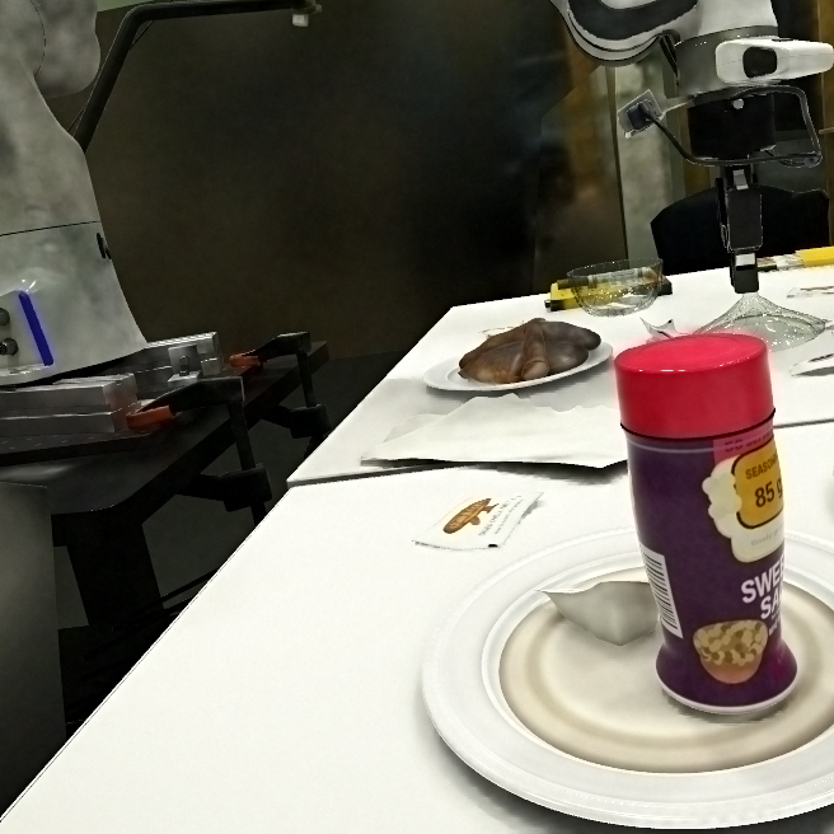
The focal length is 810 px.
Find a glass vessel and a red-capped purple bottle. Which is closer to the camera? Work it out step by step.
Glass vessel: pixel (615, 298), depth: about 98.9 cm
Red-capped purple bottle: pixel (730, 571), depth: about 25.4 cm
Comparison: 25.4 < 98.9
Closer to the camera: red-capped purple bottle
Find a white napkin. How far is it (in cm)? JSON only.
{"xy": [571, 441], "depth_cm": 56.2}
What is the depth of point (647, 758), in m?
0.256
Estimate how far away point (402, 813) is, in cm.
25.3
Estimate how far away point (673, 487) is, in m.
0.253
